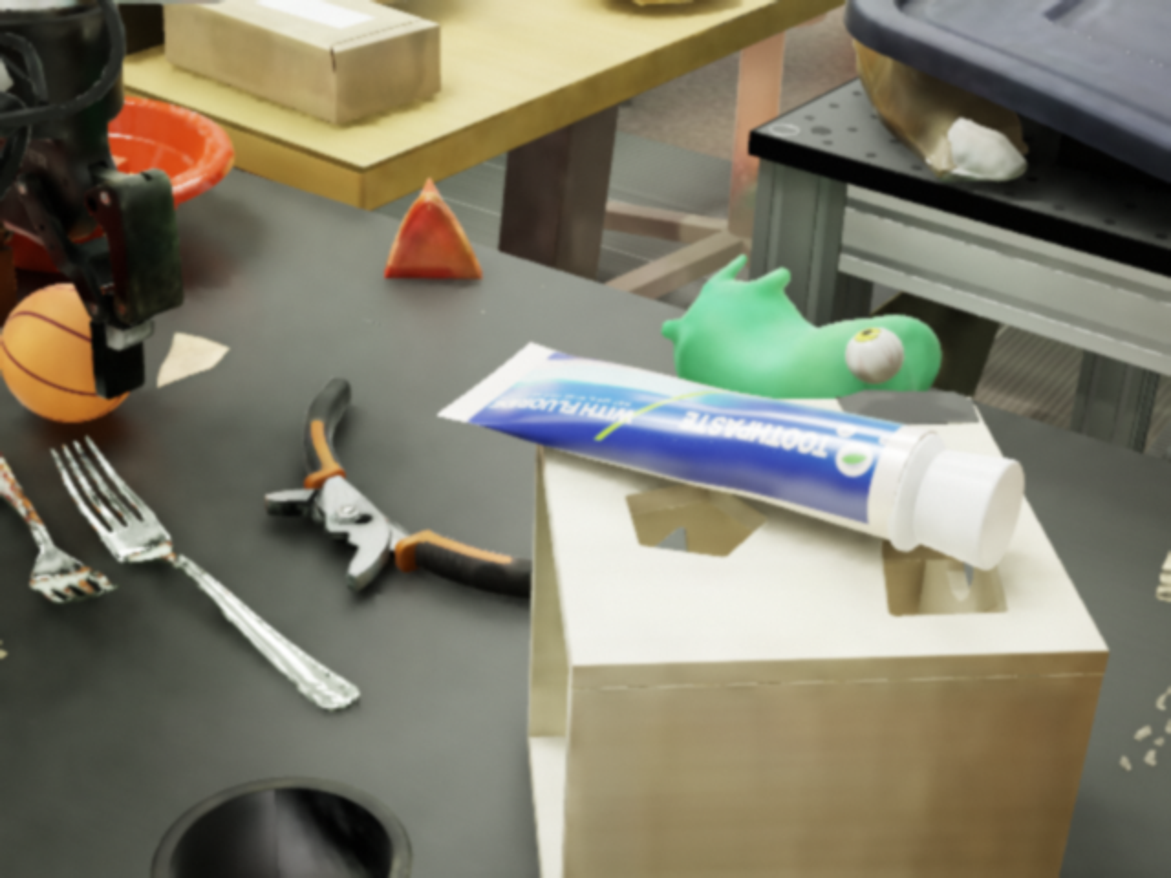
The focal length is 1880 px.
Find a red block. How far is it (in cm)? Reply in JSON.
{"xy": [430, 253], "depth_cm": 98.8}
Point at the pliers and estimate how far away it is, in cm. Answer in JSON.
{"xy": [386, 538], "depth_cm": 75.7}
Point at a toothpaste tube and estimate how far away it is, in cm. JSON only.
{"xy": [582, 405], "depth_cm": 55.9}
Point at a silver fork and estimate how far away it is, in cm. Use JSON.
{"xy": [50, 560], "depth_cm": 74.8}
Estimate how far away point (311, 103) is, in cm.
111.7
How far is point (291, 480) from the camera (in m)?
0.816
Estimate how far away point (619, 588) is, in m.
0.508
